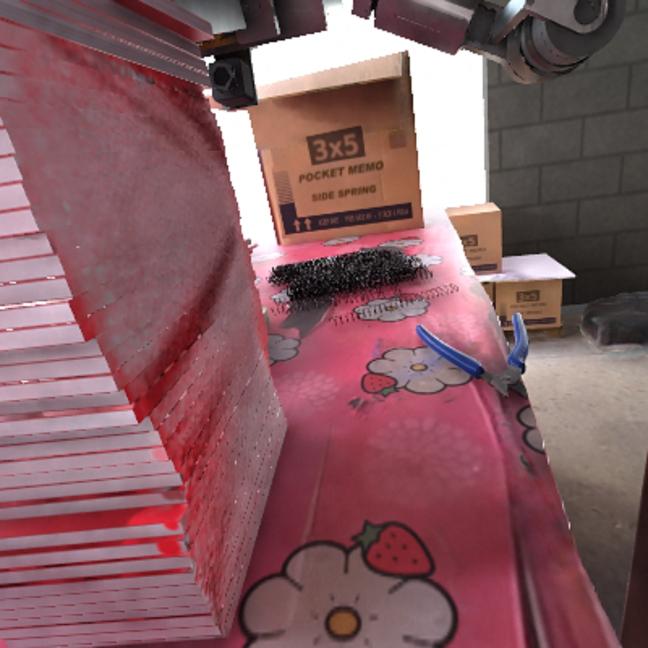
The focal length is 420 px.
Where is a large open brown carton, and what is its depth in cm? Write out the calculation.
Position in the image: (360, 148)
Opposite edges: (316, 71), (337, 237)
Apparent size = sqrt((337 - 316)^2 + (237 - 71)^2) = 167 px
Real size: about 29.3 cm
Distance = focal length * real size / apparent size = 420 * 29.3 / 167 = 73.7 cm
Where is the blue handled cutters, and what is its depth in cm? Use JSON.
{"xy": [517, 362], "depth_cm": 28.5}
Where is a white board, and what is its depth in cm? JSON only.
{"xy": [553, 271], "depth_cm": 189.8}
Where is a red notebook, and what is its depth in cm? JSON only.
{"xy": [193, 29], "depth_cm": 17.3}
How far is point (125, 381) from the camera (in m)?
0.121
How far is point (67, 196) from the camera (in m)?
0.108
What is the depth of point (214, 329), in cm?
18.0
